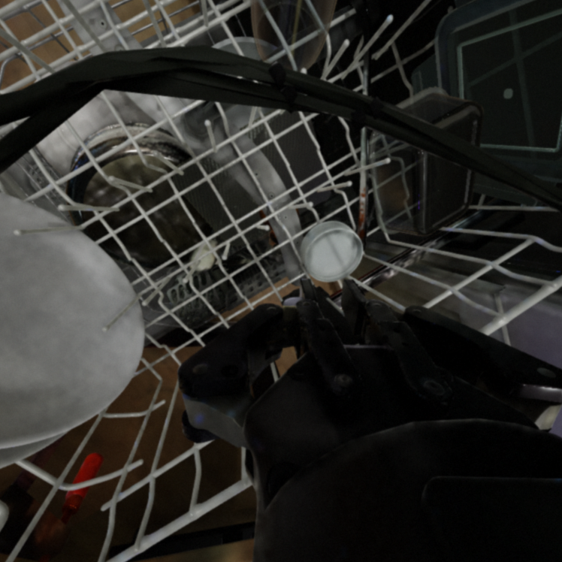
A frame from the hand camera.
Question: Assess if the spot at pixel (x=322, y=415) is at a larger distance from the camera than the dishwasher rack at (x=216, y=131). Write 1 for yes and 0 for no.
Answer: 0

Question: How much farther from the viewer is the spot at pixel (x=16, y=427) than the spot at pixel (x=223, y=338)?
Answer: 2.0 inches.

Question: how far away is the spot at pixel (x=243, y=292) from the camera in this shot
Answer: 17.6 inches.

